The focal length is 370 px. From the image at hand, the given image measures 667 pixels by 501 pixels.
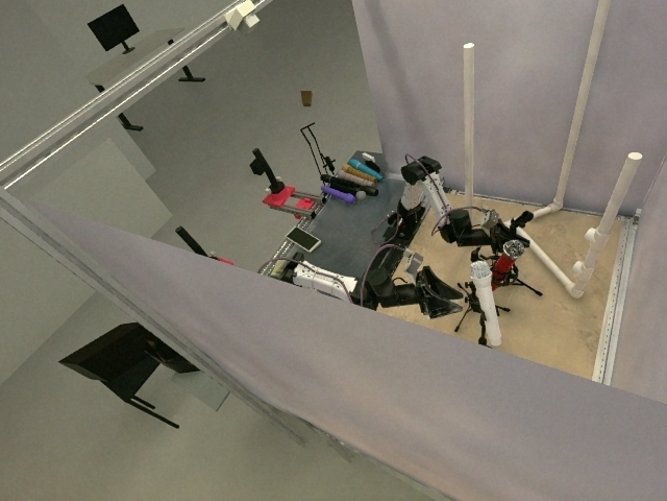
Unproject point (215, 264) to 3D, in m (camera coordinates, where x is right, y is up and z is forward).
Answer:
(-0.144, -0.017, 0.454)

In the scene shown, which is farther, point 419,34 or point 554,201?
point 554,201

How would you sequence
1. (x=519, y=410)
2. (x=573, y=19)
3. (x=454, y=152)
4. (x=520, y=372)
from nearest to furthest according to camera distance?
(x=520, y=372) < (x=519, y=410) < (x=573, y=19) < (x=454, y=152)

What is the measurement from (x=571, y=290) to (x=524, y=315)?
169 millimetres

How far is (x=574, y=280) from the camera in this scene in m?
1.286

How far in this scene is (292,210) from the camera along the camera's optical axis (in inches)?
74.58

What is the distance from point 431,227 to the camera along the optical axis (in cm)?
161.5

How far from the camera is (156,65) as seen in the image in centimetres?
81.0

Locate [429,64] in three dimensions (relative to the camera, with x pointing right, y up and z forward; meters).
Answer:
(0.358, 0.690, 1.386)

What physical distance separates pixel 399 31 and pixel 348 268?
3.004 feet

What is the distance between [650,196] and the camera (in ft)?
4.195

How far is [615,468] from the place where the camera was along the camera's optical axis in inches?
13.73

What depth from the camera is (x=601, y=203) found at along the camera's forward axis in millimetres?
1438

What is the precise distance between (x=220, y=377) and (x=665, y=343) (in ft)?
3.858

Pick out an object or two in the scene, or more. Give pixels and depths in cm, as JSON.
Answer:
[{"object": "red microphone", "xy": [507, 258], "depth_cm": 99.5}, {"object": "white pipe stand", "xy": [599, 238], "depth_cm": 101.0}, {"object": "white microphone", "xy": [484, 284], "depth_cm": 90.3}, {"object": "black tripod stand", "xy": [472, 260], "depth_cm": 111.0}]

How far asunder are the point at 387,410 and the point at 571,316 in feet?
3.011

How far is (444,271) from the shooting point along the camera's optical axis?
1450mm

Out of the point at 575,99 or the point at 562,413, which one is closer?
the point at 562,413
